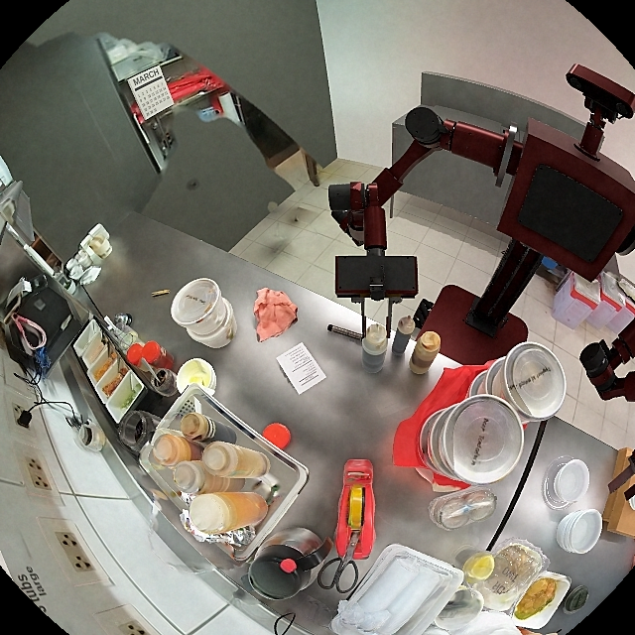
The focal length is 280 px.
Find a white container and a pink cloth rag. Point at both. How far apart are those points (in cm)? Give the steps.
White container: at (187, 376), depth ~ 68.1 cm
Pink cloth rag: at (276, 316), depth ~ 74.8 cm
Offset in the image plane ~ 29.0 cm
Depth offset = 74.8 - 68.1 = 6.7 cm
Straight-line distance = sqrt(offset in the image plane**2 + depth offset**2) = sqrt(29.0**2 + 6.7**2) = 29.8 cm
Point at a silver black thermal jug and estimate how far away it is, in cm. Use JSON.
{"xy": [268, 576], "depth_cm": 29.0}
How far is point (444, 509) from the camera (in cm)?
38.8
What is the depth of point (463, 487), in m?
0.437
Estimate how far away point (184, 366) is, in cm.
67.1
